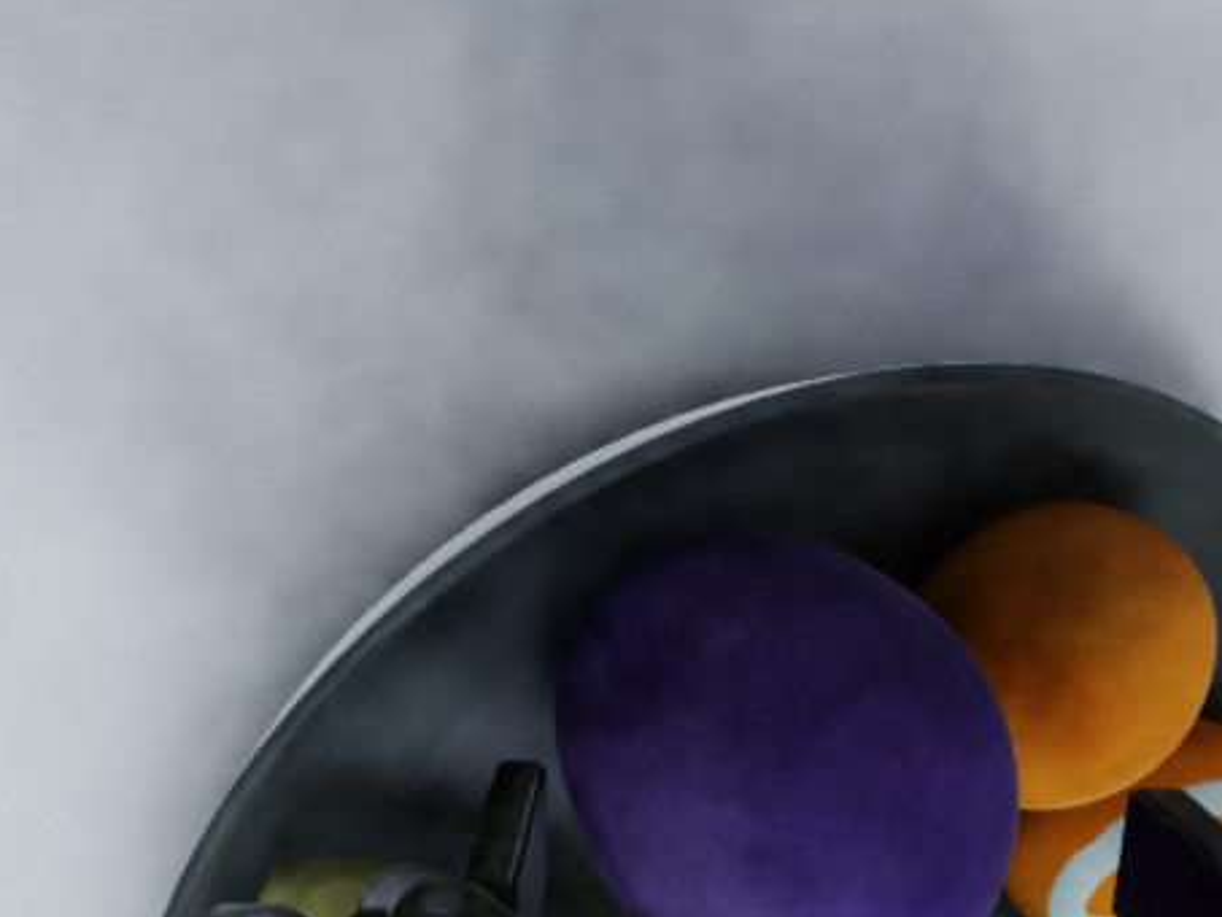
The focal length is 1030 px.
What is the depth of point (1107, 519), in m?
0.178
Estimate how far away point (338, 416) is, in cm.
15.9
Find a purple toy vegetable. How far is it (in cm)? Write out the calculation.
Location: (745, 861)
Edges: (596, 861), (988, 682)
Apparent span = sqrt((988 - 596)**2 + (861 - 682)**2) = 431 px
Real span ~ 6.4 cm
Depth = focal length * real span / apparent span = 1030 * 6.4 / 431 = 15.3 cm
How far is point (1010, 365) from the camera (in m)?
0.147
